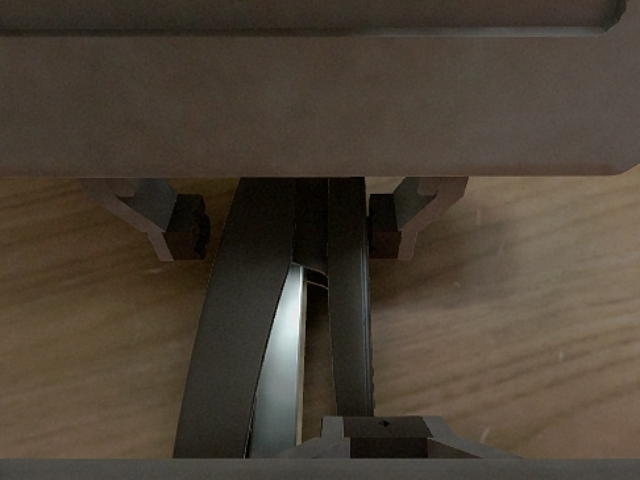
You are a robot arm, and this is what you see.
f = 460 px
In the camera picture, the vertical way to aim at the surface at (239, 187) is up.
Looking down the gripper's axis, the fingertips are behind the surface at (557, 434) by 4.8 cm.
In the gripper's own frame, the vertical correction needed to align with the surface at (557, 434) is 1.4 cm down.
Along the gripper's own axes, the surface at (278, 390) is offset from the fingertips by 2.9 cm to the left, 0.7 cm up and 2.5 cm forward.
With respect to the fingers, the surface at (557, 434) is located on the right.
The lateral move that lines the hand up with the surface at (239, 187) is 4.5 cm to the left.
